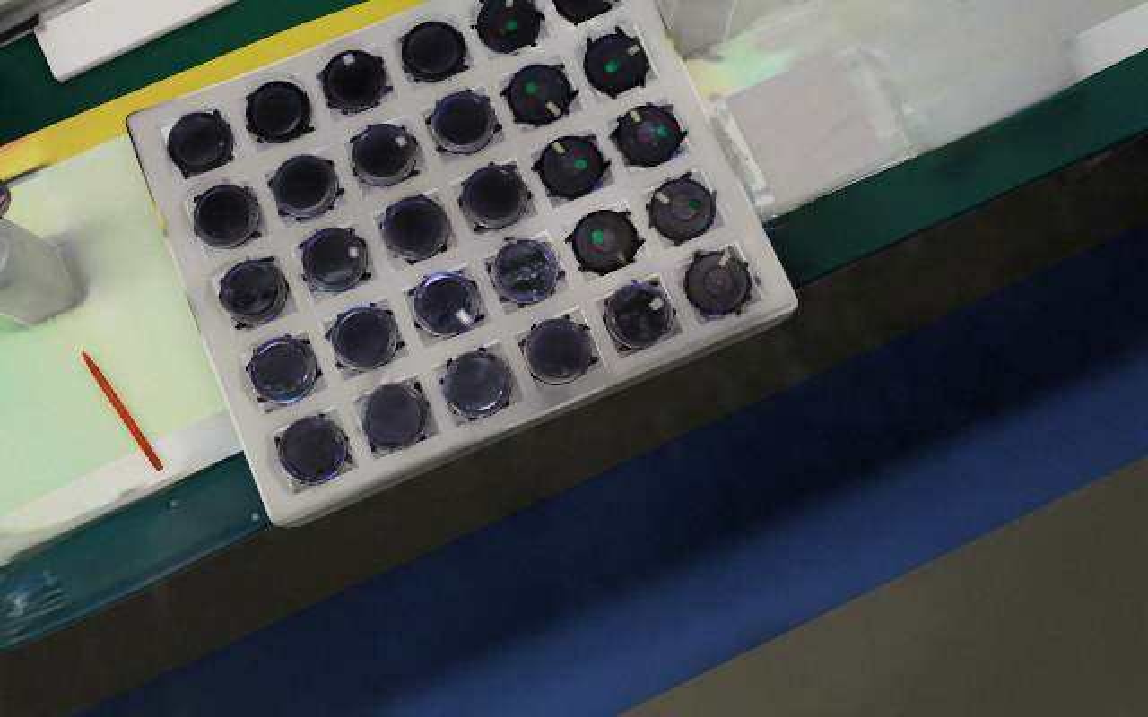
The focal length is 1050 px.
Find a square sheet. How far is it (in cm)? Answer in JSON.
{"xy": [799, 131], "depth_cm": 86.5}
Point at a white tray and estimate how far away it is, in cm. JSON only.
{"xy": [501, 330], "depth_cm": 79.2}
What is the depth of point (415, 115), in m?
0.82
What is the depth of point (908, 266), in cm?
161.9
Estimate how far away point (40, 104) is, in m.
0.89
